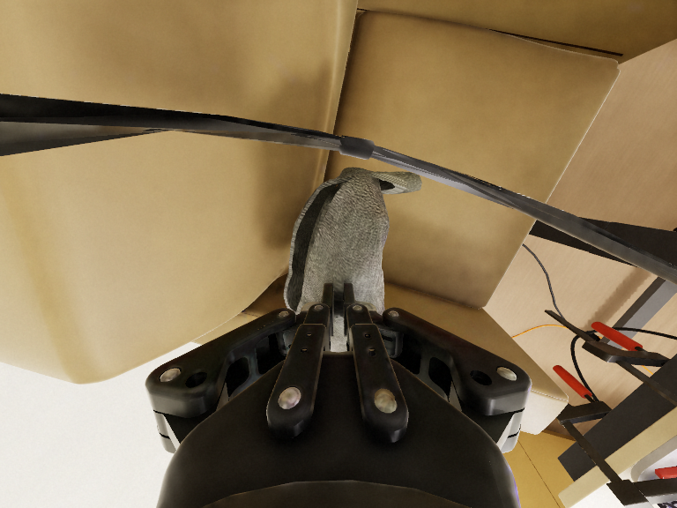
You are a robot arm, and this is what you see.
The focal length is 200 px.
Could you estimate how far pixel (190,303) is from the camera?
Looks like 239 mm.
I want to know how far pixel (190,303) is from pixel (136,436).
Somewhere around 468 mm.
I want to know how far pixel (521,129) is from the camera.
It's about 395 mm away.
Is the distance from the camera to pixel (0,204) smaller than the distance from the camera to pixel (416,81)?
Yes.
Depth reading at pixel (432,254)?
499 mm, roughly.
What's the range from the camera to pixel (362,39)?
Roughly 418 mm from the viewpoint.
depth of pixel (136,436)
437 mm or so.
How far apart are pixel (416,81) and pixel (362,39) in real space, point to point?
146 mm or so.
